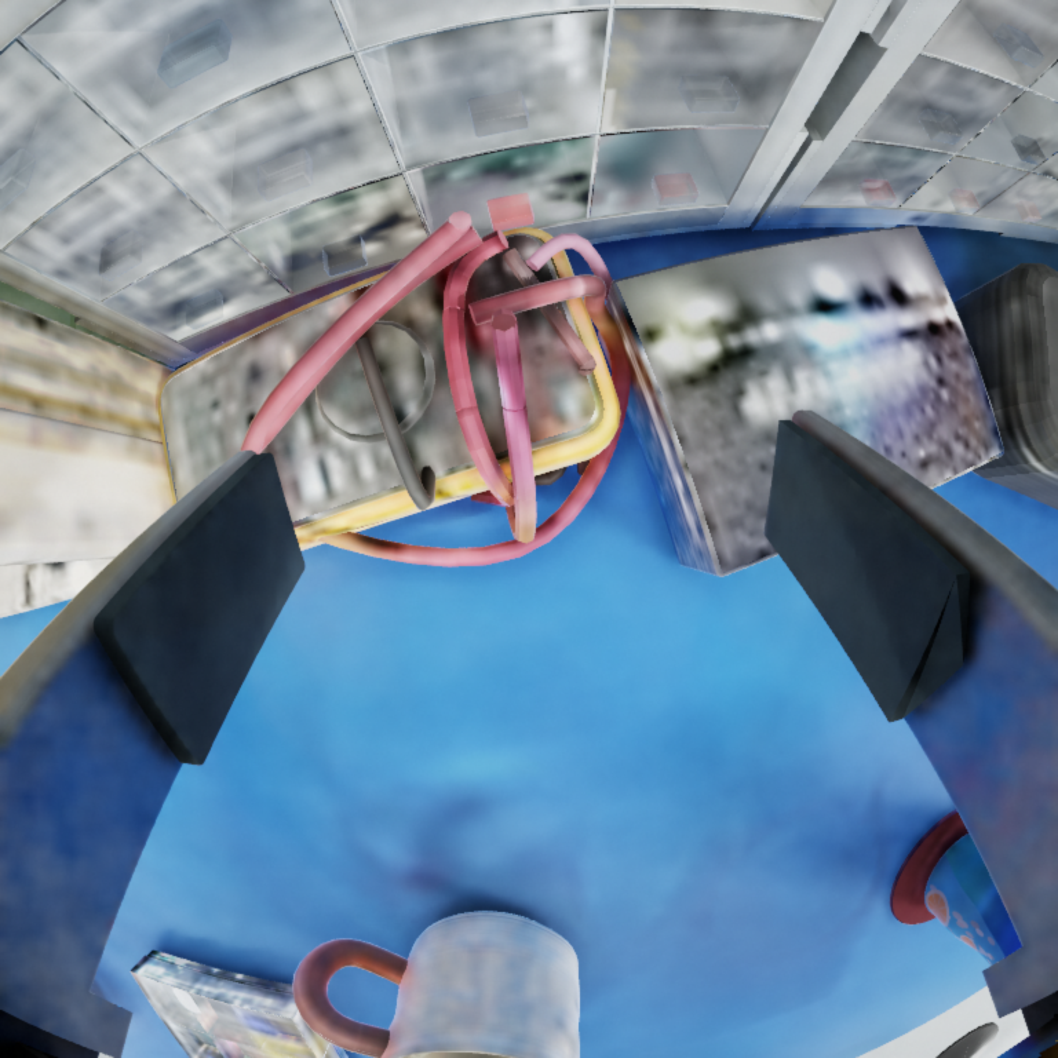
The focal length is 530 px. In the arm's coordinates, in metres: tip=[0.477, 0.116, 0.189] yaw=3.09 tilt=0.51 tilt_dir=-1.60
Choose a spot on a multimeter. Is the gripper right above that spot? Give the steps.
Multimeter: at (565, 332)
Going straight down, the gripper lands at: (538, 513)
Offset right in the image ≈ 0.013 m
Offset up in the image ≈ 0.055 m
Image right, in the arm's axes = (cos(yaw), sin(yaw)) = (cos(3.09), sin(3.09)) = (-0.999, 0.052)
Image up, in the arm's axes = (-sin(yaw), cos(yaw)) = (-0.052, -0.999)
Move = offset right · image right + offset up · image up = 0.013 · (-0.999, 0.052) + 0.055 · (-0.052, -0.999) = (-0.016, -0.054) m
Goal = tip + move = (0.477, 0.116) + (-0.016, -0.054) = (0.461, 0.062) m
Distance to move = √((-0.016)² + (-0.054)²) = 0.056 m
Lined up (within 0.02 m)? 0.056 ≥ 0.02, so no
